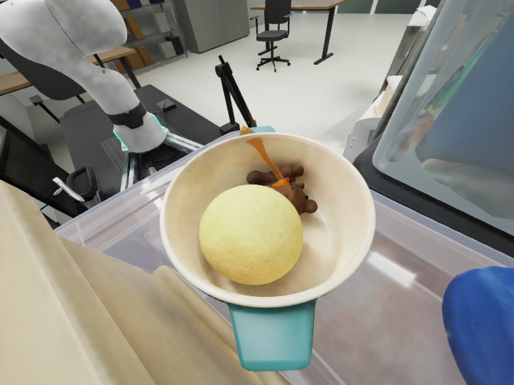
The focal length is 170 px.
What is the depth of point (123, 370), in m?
0.025
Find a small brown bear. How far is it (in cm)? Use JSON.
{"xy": [272, 180], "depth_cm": 15.3}
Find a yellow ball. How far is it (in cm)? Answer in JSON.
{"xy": [237, 246], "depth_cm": 8.5}
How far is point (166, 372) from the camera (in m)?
0.044
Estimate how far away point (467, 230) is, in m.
0.181
